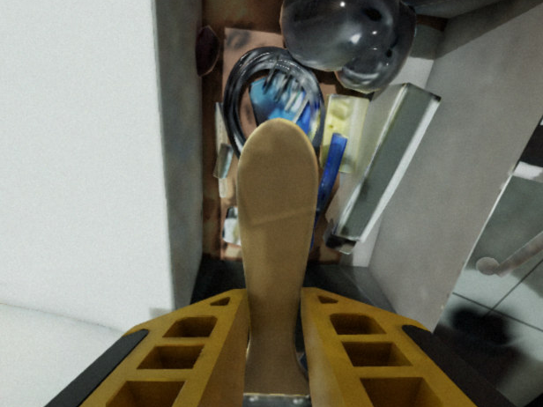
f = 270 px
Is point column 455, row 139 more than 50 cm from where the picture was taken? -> no
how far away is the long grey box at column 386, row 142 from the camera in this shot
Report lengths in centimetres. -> 19.9 cm
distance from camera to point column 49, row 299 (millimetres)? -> 190 mm
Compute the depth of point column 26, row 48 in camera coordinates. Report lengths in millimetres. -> 130 mm
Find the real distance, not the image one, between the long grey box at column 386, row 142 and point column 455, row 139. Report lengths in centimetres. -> 4.5 cm
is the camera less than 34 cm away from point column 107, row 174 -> yes
